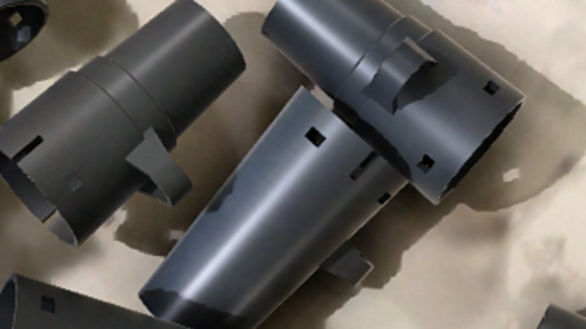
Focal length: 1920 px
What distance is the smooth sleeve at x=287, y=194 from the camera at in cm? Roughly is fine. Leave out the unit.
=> 33
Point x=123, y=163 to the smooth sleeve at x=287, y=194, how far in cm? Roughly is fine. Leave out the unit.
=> 3
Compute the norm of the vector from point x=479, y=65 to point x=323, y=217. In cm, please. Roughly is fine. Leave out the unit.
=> 4
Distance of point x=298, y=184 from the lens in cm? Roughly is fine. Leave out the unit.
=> 33
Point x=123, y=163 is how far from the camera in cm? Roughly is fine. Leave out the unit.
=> 33
